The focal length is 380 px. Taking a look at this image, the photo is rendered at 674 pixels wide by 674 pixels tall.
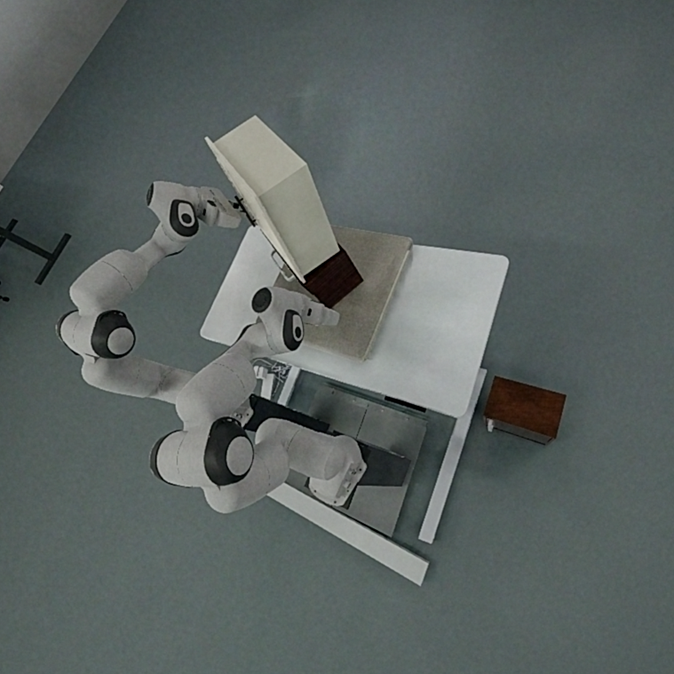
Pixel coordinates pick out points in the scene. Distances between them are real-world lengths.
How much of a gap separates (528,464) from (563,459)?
6.02 inches

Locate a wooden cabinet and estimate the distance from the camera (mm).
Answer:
(520, 417), 1650 mm

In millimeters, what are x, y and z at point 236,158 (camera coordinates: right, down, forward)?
(-281, -500, 1068)

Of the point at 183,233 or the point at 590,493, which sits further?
the point at 590,493

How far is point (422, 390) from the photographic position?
1.297 meters

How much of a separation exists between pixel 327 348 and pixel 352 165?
2.032m

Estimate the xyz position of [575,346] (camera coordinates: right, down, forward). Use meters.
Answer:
(1.216, 0.050, 1.942)

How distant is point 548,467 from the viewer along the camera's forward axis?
1806 mm

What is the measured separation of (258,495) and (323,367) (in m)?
0.706

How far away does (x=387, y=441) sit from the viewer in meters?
2.060

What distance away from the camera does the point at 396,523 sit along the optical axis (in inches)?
77.02

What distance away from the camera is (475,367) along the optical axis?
1.260m

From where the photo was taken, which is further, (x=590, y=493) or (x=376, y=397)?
(x=376, y=397)

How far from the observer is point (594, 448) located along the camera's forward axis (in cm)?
176.8

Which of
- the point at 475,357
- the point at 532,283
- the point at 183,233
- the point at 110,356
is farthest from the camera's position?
the point at 532,283

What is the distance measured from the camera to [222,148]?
1.105 m

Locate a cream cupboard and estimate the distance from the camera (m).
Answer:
(265, 193), 0.980 m

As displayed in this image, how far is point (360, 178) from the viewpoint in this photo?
9.379ft

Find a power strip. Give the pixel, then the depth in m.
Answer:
(267, 384), 2.489 m

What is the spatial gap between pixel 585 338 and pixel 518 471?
2.473 ft
